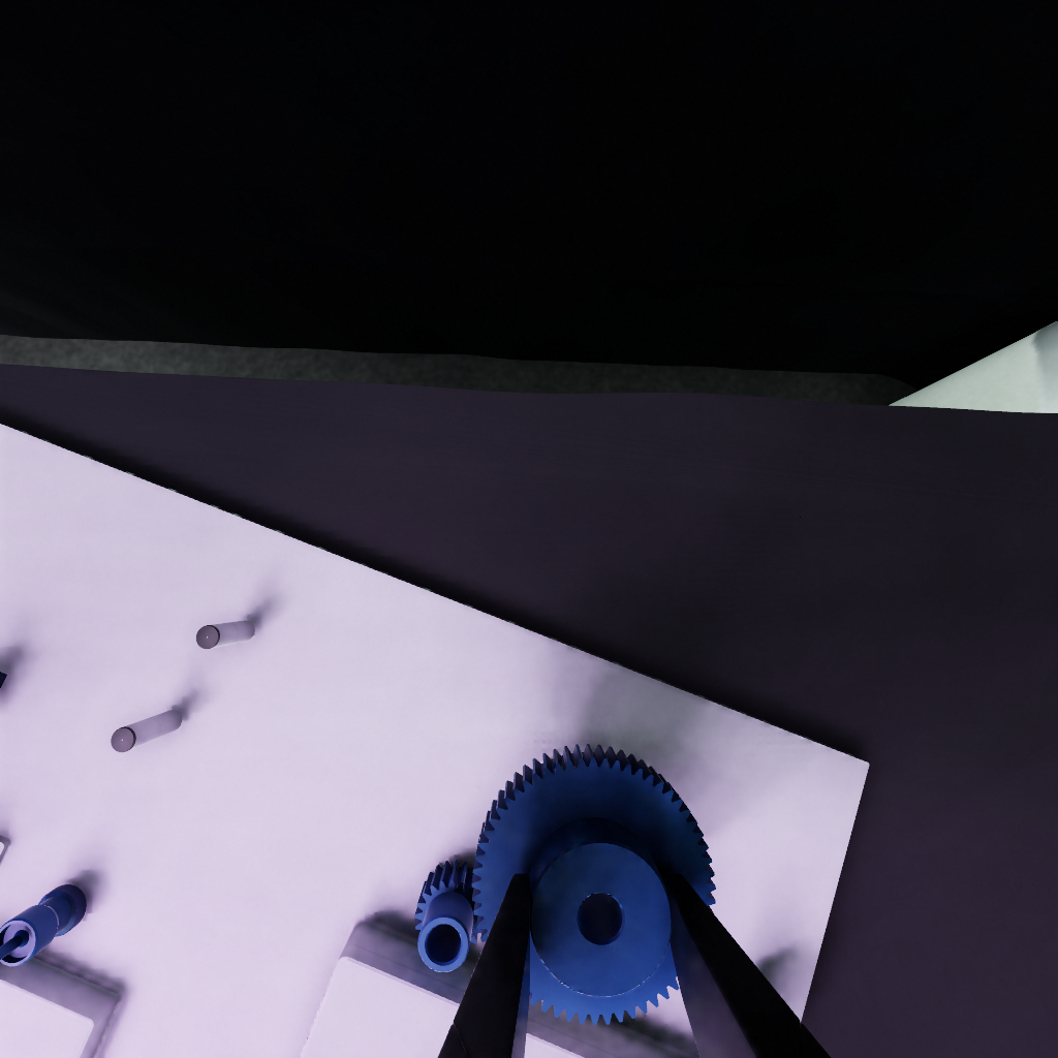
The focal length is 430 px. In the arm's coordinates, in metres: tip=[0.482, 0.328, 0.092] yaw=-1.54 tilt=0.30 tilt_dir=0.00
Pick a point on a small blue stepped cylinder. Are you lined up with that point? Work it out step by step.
Small blue stepped cylinder: at (68, 902)
Going straight down, the gripper lands at: (570, 799)
Offset right in the picture ≈ -0.169 m
Offset up in the picture ≈ -0.029 m
Picture right, in the arm's axes = (cos(yaw), sin(yaw)) = (cos(-1.54), sin(-1.54)) = (0.031, -1.000)
Picture up, in the arm's axes = (-sin(yaw), cos(yaw)) = (1.000, 0.031)
Move = offset right · picture right + offset up · picture up = -0.169 · (0.031, -1.000) + (-0.029) · (1.000, 0.031) = (-0.034, 0.168) m
Target = tip + move = (0.482, 0.328) + (-0.034, 0.168) = (0.448, 0.496) m
Length of the move = √((-0.034)² + 0.168²) = 0.171 m
Lined up (within 0.02 m)? 0.171 ≥ 0.02, so no
